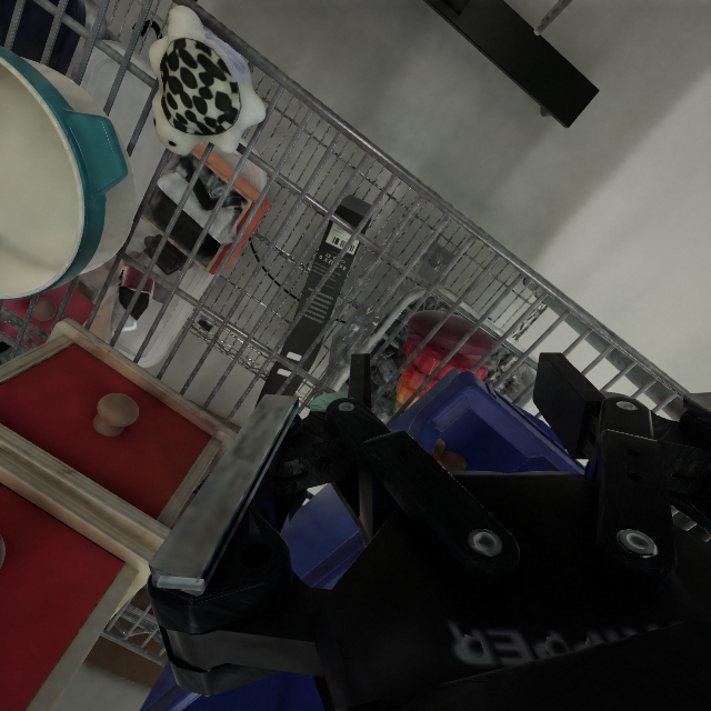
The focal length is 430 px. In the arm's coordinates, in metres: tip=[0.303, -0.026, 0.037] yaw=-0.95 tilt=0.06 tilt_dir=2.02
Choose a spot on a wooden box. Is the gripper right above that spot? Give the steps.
Wooden box: at (160, 454)
Going straight down, the gripper lands at: (429, 292)
Gap right in the image ≈ -0.174 m
Gap up in the image ≈ -0.096 m
Image right, in the arm's axes = (cos(yaw), sin(yaw)) = (cos(-0.95), sin(-0.95)) = (0.582, -0.813)
Image up, in the arm's axes = (-sin(yaw), cos(yaw)) = (0.813, 0.582)
Move = gap right × image right + gap up × image up = -0.174 × (0.582, -0.813) + (-0.096) × (0.813, 0.582) = (-0.179, 0.086) m
Target = tip + move = (0.303, -0.026) + (-0.179, 0.086) = (0.124, 0.060) m
Distance to move = √((-0.179)² + 0.086²) = 0.199 m
Lined up (within 0.02 m)? 0.199 ≥ 0.02, so no
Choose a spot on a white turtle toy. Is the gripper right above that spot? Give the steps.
White turtle toy: at (206, 103)
Going straight down, the gripper lands at: (429, 292)
Gap right in the image ≈ -0.122 m
Gap up in the image ≈ 0.107 m
Image right, in the arm's axes = (cos(yaw), sin(yaw)) = (cos(-0.95), sin(-0.95)) = (0.582, -0.813)
Image up, in the arm's axes = (-sin(yaw), cos(yaw)) = (0.813, 0.582)
Move = gap right × image right + gap up × image up = -0.122 × (0.582, -0.813) + 0.107 × (0.813, 0.582) = (0.016, 0.161) m
Target = tip + move = (0.303, -0.026) + (0.016, 0.161) = (0.319, 0.135) m
Distance to move = √(0.016² + 0.161²) = 0.162 m
Lined up (within 0.02 m)? 0.162 ≥ 0.02, so no
